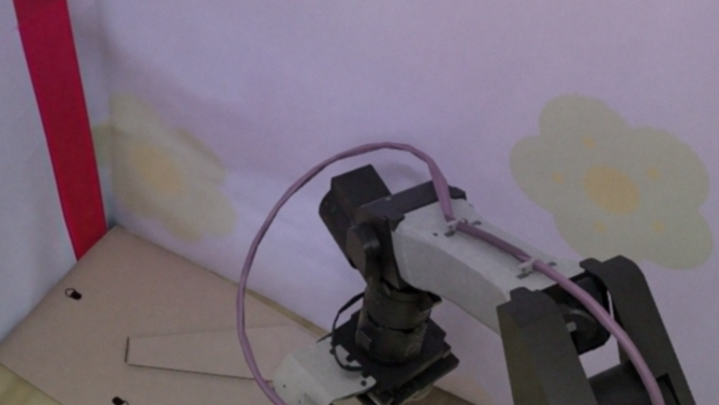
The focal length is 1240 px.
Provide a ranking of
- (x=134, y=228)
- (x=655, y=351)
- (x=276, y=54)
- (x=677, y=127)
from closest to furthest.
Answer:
(x=655, y=351) → (x=677, y=127) → (x=276, y=54) → (x=134, y=228)

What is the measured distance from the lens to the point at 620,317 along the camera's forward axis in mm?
745

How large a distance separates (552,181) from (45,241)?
1.810ft

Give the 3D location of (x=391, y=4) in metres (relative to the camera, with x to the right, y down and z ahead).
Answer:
(0.024, -0.148, 0.927)

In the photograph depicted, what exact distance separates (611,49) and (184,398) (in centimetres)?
57.8

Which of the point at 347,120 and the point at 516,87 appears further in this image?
the point at 347,120

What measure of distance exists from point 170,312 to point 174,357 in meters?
0.058

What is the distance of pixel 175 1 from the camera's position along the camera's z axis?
3.535ft

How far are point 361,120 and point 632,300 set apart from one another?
0.351m

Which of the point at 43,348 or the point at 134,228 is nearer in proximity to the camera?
the point at 43,348

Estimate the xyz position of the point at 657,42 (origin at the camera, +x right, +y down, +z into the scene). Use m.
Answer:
(0.194, -0.104, 0.810)

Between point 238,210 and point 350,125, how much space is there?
0.222 metres

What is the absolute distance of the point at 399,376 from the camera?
1.049 meters

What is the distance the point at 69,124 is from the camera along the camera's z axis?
1.197m

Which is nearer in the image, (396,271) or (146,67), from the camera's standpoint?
(396,271)

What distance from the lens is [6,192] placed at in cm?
114.6

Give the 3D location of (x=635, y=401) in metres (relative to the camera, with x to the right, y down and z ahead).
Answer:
(0.165, 0.119, 0.742)

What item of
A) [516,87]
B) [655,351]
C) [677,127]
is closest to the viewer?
[655,351]

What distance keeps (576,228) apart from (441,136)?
0.128 metres

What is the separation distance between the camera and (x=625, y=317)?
74.5 centimetres

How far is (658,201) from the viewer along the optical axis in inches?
35.31

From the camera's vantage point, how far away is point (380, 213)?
3.016 feet

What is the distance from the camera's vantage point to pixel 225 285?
1290mm
